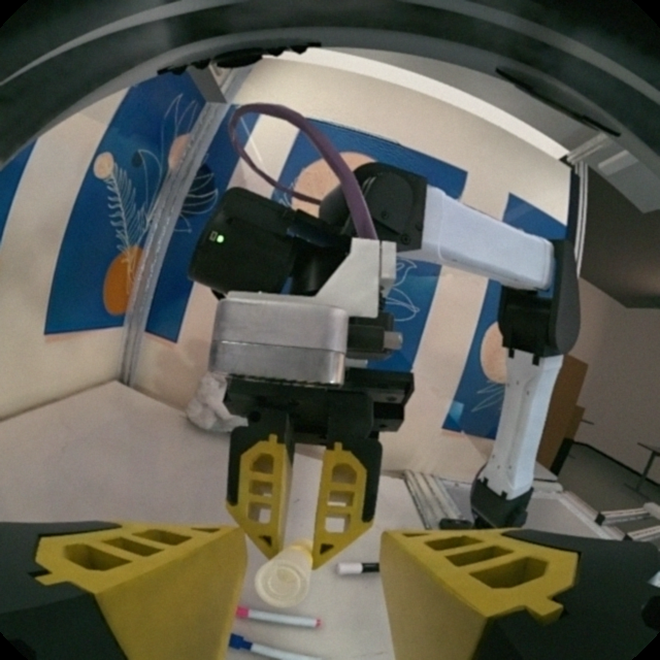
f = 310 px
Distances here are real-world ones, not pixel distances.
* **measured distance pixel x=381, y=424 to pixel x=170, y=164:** 721 mm
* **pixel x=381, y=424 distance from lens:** 165 mm
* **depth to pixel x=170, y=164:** 578 mm
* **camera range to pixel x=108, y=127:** 348 mm
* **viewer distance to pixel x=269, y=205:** 190 mm
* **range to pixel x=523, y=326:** 305 mm
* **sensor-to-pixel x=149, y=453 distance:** 416 mm
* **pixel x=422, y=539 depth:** 54 mm
